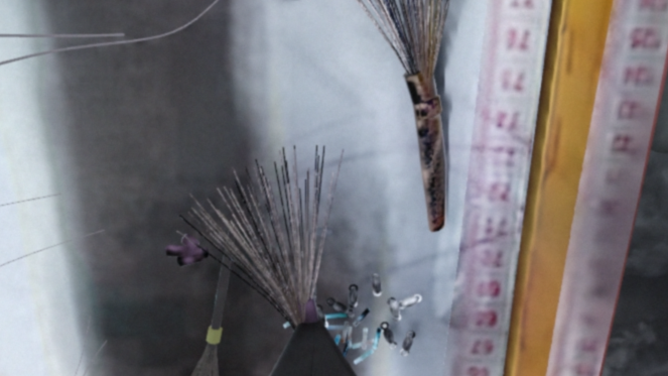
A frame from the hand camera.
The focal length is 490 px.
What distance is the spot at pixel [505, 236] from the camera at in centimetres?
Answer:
It's 14.0 centimeters away.
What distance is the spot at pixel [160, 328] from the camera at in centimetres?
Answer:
It's 15.3 centimeters away.
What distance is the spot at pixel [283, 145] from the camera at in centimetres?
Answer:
It's 13.4 centimeters away.
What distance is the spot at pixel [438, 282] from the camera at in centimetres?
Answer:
It's 14.6 centimeters away.
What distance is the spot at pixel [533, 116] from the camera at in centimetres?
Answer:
It's 13.0 centimeters away.
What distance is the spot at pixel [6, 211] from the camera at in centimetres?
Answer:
It's 14.2 centimeters away.
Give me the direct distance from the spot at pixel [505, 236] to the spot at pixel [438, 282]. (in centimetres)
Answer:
Straight line: 2.3 centimeters.
